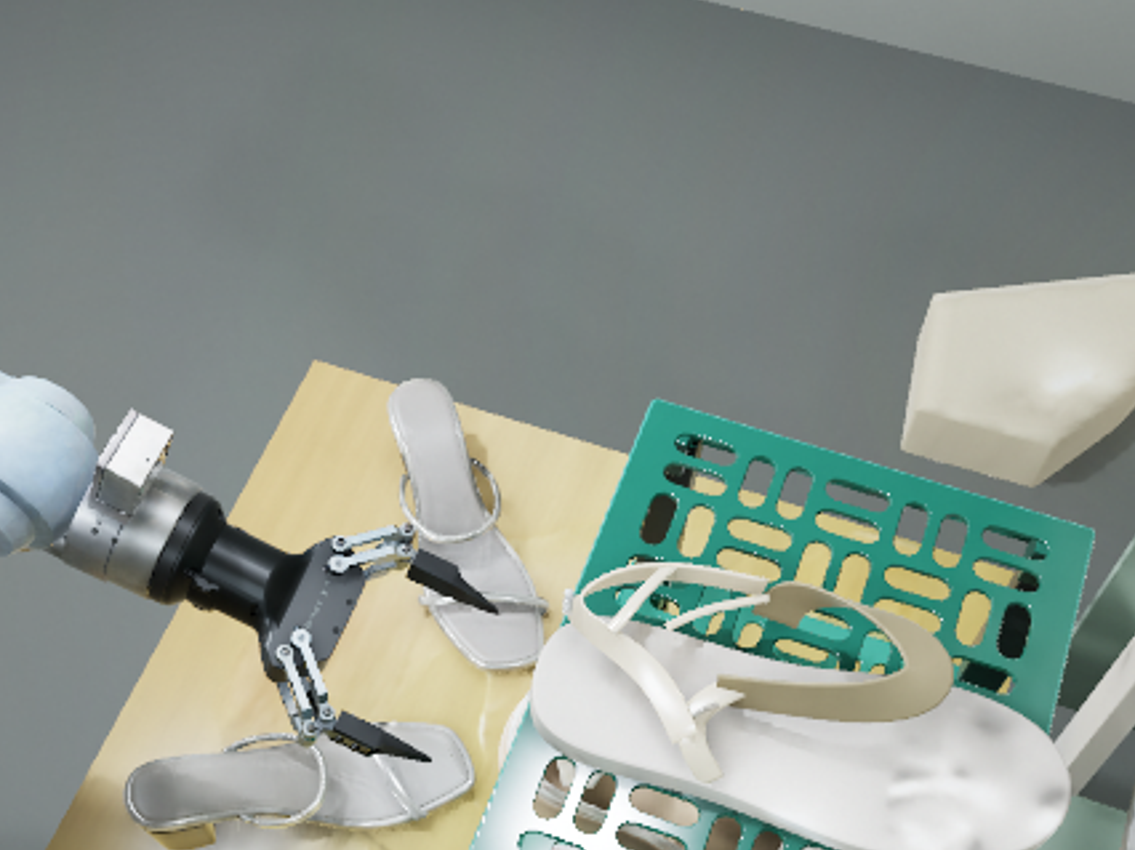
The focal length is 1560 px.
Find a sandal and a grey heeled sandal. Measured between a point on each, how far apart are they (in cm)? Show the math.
Sandal: pixel (925, 752), depth ≈ 74.9 cm
Grey heeled sandal: pixel (190, 811), depth ≈ 116.7 cm
Gap in the image plane ≈ 42.7 cm
Depth gap = 116.7 − 74.9 = 41.8 cm
Total distance = √(gap in the image plane² + depth gap²) = √(42.7² + 41.8²) = 59.8 cm
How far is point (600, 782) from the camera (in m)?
0.915
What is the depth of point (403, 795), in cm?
121.4
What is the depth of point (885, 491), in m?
0.833
